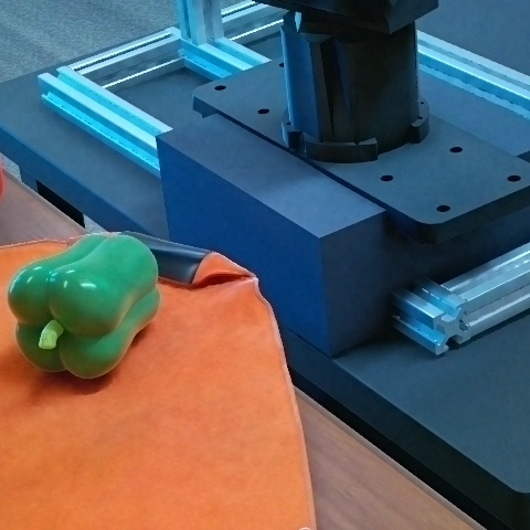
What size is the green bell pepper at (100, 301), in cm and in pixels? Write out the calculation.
Physical size: about 6.0 cm
Endpoints: (16, 343), (157, 274)
Size in the image = sqrt((157 - 16)^2 + (343 - 274)^2) = 157 px
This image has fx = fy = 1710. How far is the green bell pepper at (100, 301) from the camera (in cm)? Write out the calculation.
Distance = focal length * physical size / size in the image = 1710 * 6.0 / 157 = 65.4 cm
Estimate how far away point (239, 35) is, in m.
1.081
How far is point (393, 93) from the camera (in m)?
0.780
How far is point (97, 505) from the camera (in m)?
0.576
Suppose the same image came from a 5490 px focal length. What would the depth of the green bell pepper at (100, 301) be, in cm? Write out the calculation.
Distance = focal length * physical size / size in the image = 5490 * 6.0 / 157 = 209.8 cm
